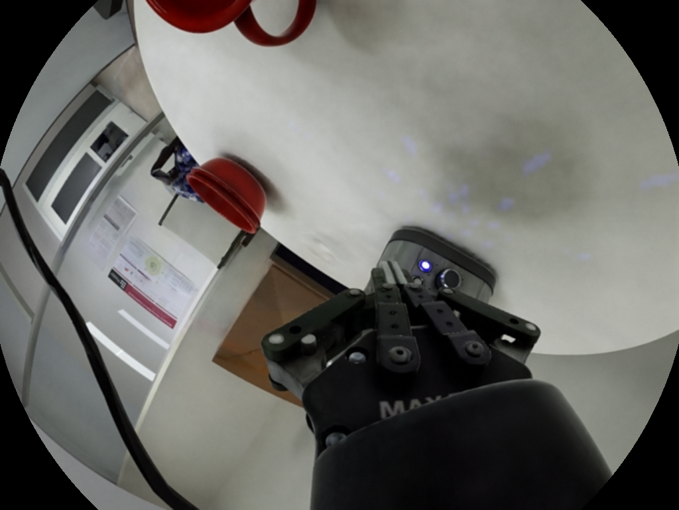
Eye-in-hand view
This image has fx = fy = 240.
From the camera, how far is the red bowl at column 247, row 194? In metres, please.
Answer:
0.346
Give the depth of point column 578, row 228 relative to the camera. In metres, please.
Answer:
0.125
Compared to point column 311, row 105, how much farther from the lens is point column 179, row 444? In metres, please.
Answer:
0.827
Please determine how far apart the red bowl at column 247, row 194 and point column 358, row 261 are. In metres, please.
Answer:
0.251
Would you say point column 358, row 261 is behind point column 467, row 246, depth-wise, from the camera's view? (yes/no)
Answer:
yes
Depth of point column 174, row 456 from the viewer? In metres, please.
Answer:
0.968
